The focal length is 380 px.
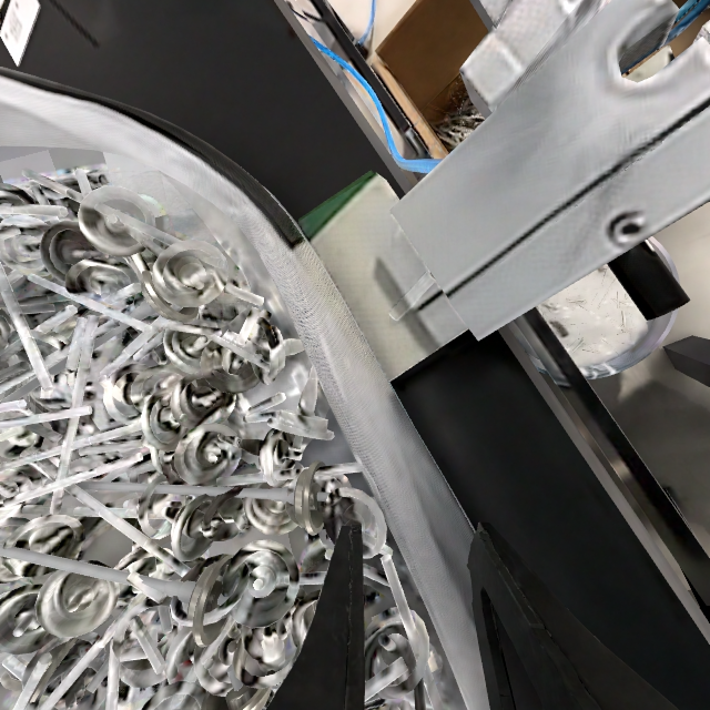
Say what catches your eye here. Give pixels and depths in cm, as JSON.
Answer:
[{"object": "translucent plastic bag", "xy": [381, 440], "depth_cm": 15.0}, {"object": "valve", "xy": [210, 599], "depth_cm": 15.2}]

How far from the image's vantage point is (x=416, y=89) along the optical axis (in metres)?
0.855

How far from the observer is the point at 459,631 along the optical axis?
0.141 metres

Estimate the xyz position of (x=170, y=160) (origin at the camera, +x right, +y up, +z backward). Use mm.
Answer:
(-73, 77, -150)

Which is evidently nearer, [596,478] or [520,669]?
[520,669]

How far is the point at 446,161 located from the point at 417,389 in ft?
0.296

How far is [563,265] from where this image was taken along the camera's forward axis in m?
0.114

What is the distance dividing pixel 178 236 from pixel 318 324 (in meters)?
0.104

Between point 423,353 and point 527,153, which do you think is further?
point 423,353

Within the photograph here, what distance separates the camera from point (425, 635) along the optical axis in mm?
154

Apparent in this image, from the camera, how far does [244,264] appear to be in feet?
0.640

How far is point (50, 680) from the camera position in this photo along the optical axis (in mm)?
175

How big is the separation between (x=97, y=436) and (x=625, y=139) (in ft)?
0.794

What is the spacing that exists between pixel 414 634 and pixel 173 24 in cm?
31.6

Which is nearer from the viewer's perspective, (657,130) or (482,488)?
(657,130)

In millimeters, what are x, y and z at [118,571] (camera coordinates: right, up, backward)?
(-103, -94, -166)

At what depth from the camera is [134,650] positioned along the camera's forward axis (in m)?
0.173

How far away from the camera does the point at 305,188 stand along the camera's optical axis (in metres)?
0.180
